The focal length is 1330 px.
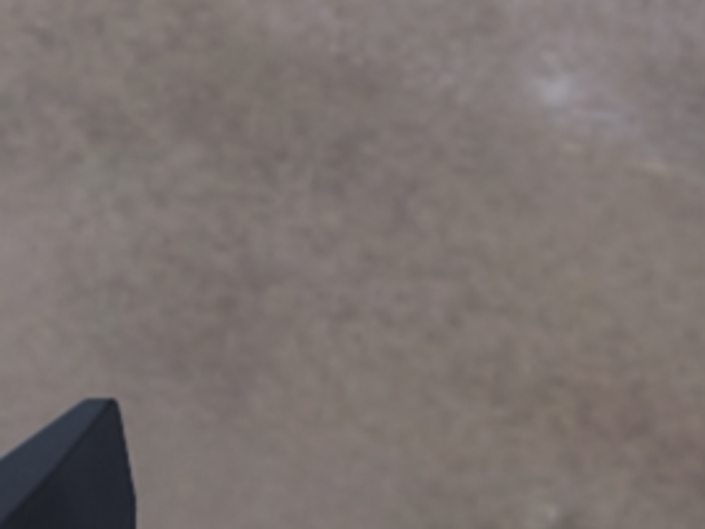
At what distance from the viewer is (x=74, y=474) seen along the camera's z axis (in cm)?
10.2

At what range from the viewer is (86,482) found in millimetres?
105

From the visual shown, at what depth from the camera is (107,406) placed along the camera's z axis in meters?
0.112

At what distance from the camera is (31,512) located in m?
0.093

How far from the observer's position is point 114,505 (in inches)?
4.49

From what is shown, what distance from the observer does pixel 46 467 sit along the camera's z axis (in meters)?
0.098
